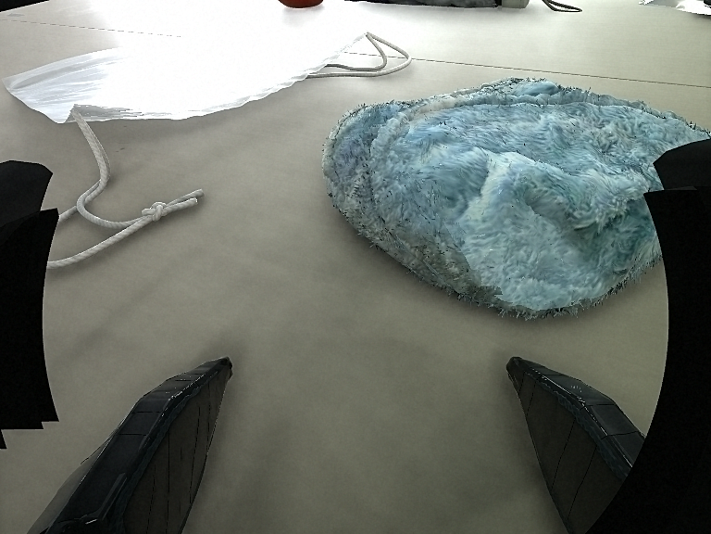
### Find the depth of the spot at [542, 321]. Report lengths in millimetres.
131 mm

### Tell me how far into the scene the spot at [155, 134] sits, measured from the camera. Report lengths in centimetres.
25.2 cm

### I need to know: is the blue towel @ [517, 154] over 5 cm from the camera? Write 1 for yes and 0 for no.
1

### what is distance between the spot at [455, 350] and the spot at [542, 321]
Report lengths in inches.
1.3 in

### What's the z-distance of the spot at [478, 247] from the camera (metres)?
0.120 m

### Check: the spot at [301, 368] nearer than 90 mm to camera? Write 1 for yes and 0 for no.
0

